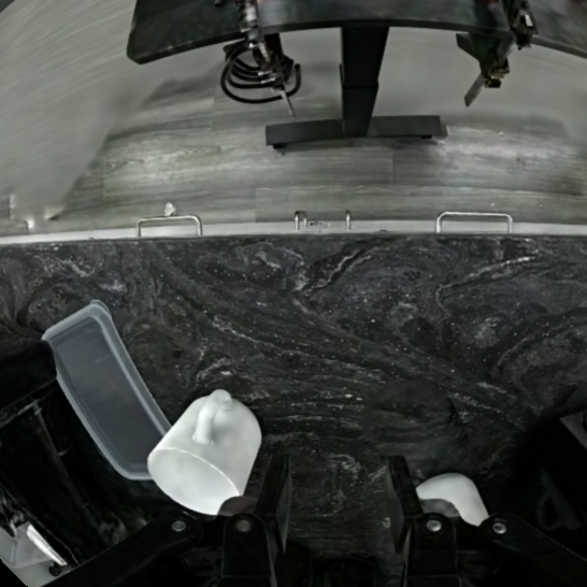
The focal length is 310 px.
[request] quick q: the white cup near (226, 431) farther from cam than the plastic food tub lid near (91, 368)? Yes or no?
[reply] No
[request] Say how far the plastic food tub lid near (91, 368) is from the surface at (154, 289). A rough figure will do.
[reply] Approximately 6 in.
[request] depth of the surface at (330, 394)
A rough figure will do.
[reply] Roughly 11 in.
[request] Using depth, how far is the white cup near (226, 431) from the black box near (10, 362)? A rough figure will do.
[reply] Estimated: 10 in.
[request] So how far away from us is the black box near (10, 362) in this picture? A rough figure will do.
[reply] Its depth is about 10 in.
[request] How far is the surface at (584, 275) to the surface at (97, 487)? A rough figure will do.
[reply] Around 27 in, point to point.
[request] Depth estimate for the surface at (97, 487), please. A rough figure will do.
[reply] Its depth is about 15 in.
